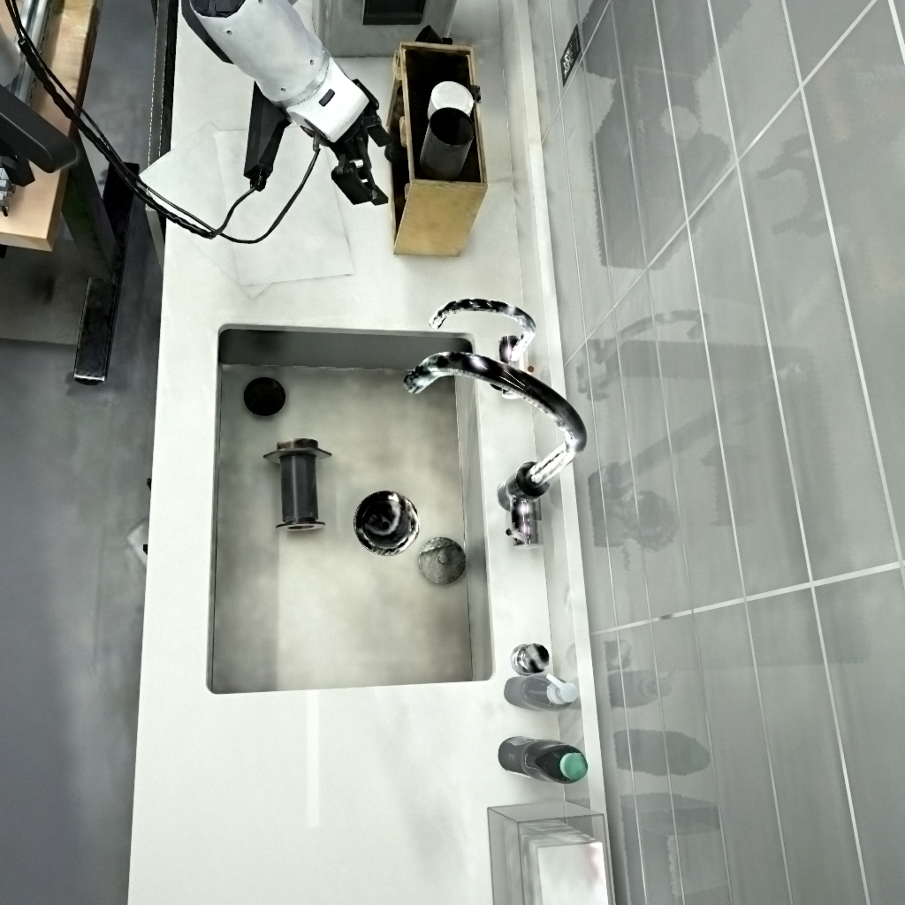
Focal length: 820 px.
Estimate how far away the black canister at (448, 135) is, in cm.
111.9
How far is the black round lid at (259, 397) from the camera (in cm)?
138.6
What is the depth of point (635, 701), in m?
0.993
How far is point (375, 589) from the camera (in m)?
1.374
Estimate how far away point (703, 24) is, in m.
0.851
